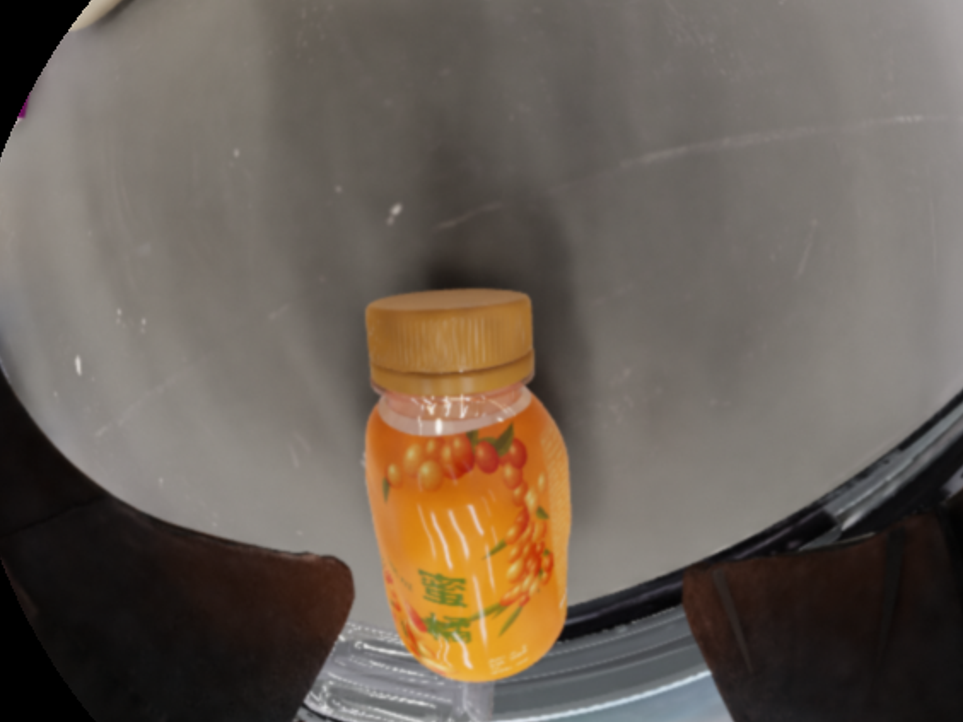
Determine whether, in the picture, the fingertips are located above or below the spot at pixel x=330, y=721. Above
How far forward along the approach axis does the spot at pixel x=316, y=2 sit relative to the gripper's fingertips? ~2.9 cm
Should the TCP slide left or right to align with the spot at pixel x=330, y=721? Left
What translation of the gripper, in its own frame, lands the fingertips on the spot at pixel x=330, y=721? Left 18.5 cm / down 31.1 cm / forward 7.6 cm
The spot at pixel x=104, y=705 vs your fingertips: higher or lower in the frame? Lower
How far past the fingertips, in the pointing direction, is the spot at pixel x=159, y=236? ~3.5 cm
